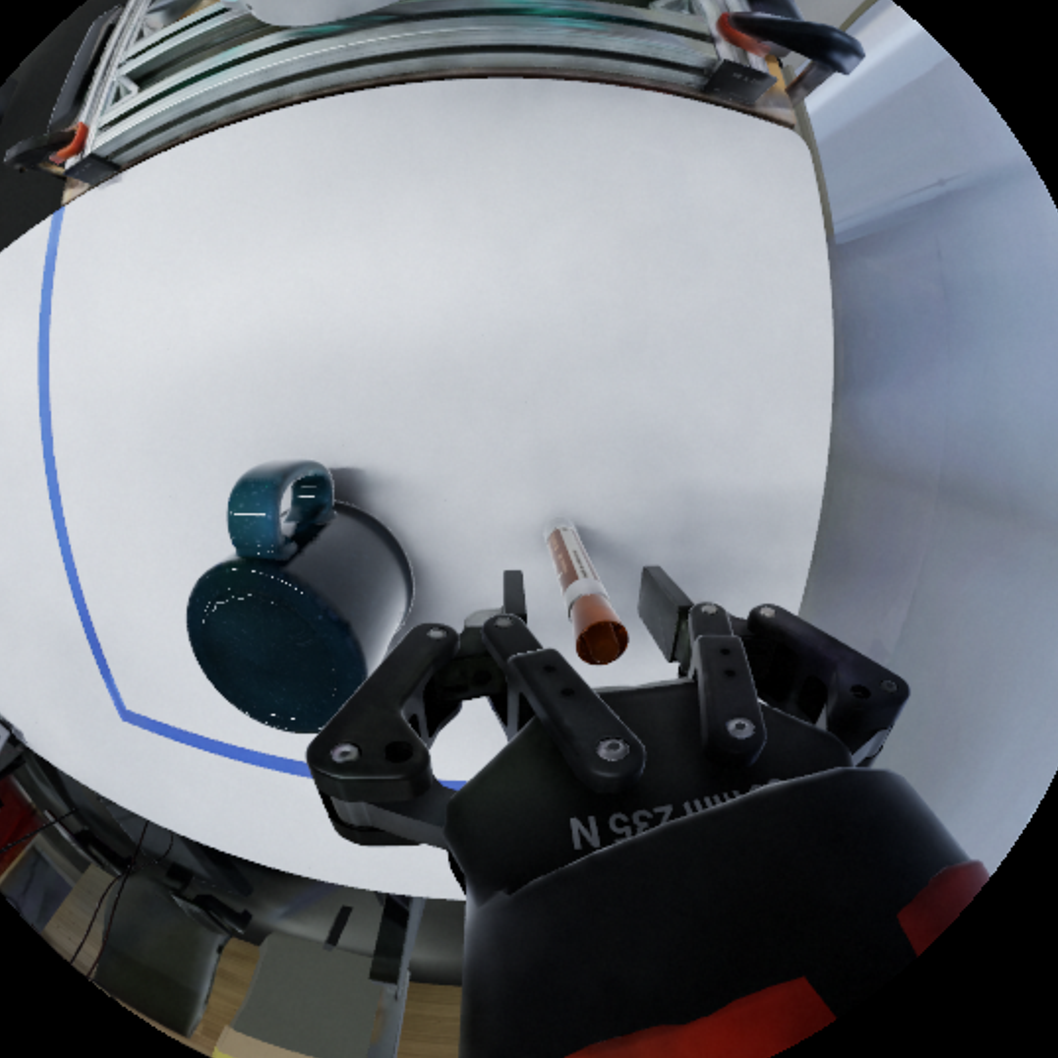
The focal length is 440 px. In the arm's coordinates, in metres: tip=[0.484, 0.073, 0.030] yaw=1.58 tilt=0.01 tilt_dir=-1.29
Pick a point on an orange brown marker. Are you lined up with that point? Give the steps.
Orange brown marker: pixel (571, 573)
Spot straight below the gripper: (560, 535)
Offset right in the picture ≈ -0.003 m
Offset up in the picture ≈ 0.003 m
Picture right, in the arm's axes = (cos(yaw), sin(yaw)) = (cos(1.58), sin(1.58)) = (-0.009, 1.000)
Picture up, in the arm's axes = (-sin(yaw), cos(yaw)) = (-1.000, -0.009)
Move = offset right × picture right + offset up × picture up = -0.003 × (-0.009, 1.000) + 0.003 × (-1.000, -0.009) = (-0.003, -0.003) m
Goal = tip + move = (0.484, 0.073) + (-0.003, -0.003) = (0.481, 0.070) m
Distance to move = √((-0.003)² + (-0.003)²) = 0.004 m
Lined up (within 0.02 m)? 0.004 < 0.02, so yes
